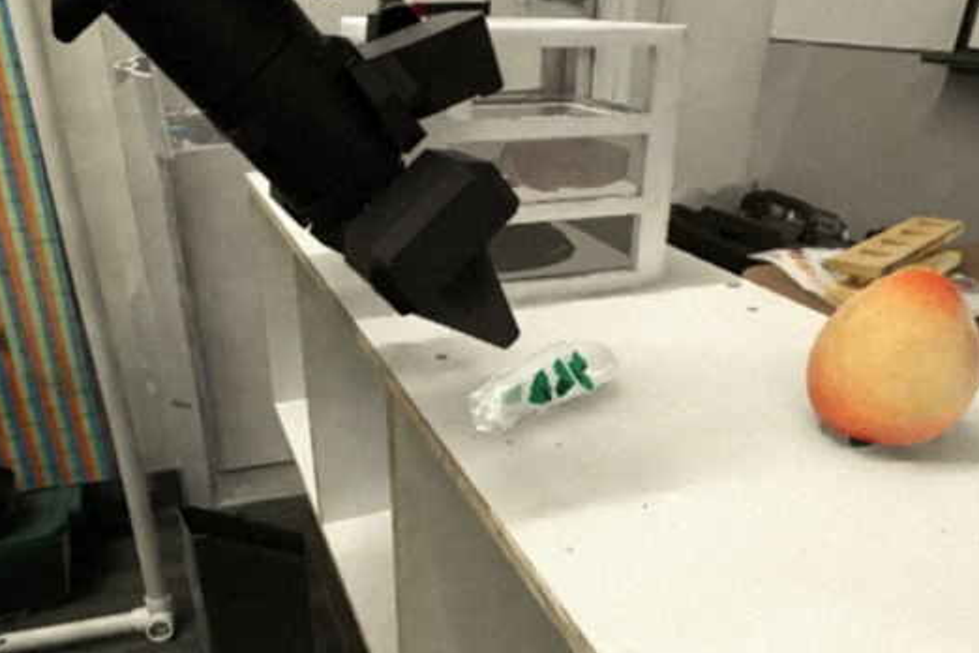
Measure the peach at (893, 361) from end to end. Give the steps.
Real size ≈ 7.3 cm
Opposite edges: (859, 292), (932, 438)
Apparent size = √((932 − 859)² + (438 − 292)²) = 163 px
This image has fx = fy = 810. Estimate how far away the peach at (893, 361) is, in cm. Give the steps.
Distance = focal length × real size ÷ apparent size = 810 × 7.3 ÷ 163 = 36.3 cm
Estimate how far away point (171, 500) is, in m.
1.678
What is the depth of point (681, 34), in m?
0.520
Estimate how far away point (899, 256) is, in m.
0.772
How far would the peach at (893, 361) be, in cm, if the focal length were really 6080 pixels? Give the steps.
Distance = focal length × real size ÷ apparent size = 6080 × 7.3 ÷ 163 = 272.3 cm
